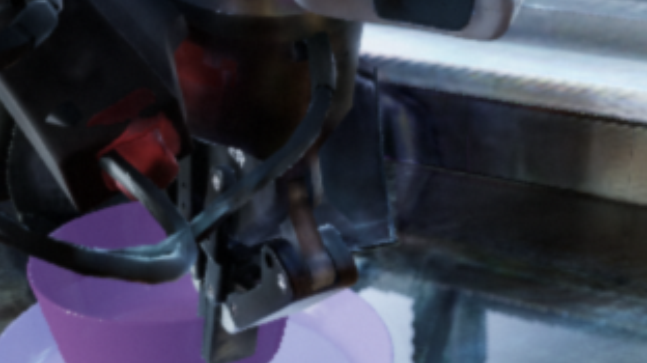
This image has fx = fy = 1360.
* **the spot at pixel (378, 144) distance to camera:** 0.798 m.
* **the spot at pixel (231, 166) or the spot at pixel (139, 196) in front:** The spot at pixel (139, 196).
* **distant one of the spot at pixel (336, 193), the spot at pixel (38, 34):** The spot at pixel (336, 193).
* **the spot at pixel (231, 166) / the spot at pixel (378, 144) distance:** 0.324 m.
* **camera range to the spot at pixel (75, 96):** 0.372 m.
